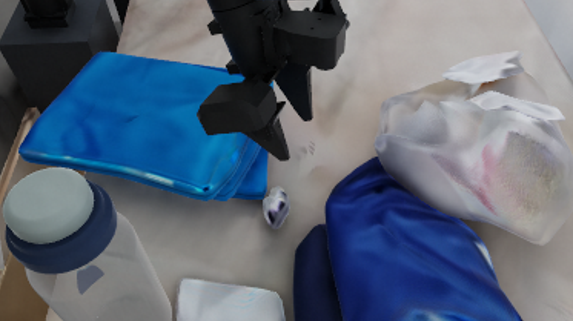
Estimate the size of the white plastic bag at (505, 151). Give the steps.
Actual size ≈ 17.1 cm
Edge pixels: (415, 196), (558, 126)
Apparent size = √((558 − 415)² + (196 − 126)²) = 159 px
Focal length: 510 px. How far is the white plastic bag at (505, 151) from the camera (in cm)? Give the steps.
Depth = focal length × actual size / apparent size = 510 × 17.1 / 159 = 54.8 cm
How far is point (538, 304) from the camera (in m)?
0.548
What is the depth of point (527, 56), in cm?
82.0
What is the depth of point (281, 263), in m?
0.574
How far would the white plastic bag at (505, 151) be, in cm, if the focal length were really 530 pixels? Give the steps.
Depth = focal length × actual size / apparent size = 530 × 17.1 / 159 = 57.0 cm
